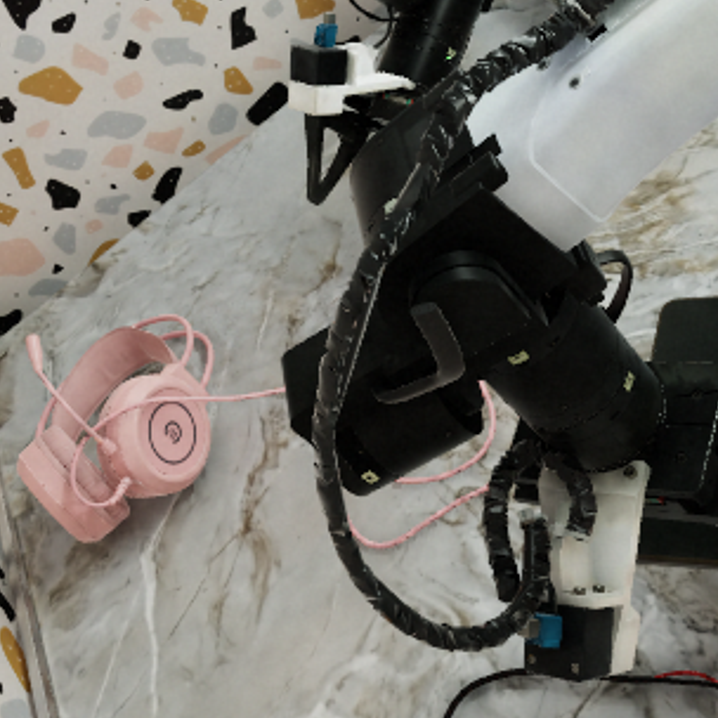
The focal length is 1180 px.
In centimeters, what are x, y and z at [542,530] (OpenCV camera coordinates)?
(7.8, 7.2, 50.5)

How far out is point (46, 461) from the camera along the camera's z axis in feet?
3.19

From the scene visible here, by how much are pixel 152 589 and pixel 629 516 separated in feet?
1.82

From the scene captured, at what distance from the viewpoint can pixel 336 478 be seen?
0.39m

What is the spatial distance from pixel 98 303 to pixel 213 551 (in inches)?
15.19

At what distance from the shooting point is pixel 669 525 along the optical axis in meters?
0.60

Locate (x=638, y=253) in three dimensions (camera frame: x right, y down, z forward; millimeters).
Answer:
(215, -81, 891)

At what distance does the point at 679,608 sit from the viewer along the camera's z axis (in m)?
0.72

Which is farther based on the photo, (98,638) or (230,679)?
(98,638)

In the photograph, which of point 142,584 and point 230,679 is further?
point 142,584

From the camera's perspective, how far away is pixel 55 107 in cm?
125.2

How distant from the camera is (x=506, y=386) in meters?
0.47

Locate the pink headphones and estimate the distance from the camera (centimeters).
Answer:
[135, 452], 95.0 centimeters

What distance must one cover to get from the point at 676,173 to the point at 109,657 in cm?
58.7

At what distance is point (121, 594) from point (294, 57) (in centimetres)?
46.0

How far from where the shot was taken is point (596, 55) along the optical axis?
376 mm

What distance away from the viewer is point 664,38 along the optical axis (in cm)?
36.4
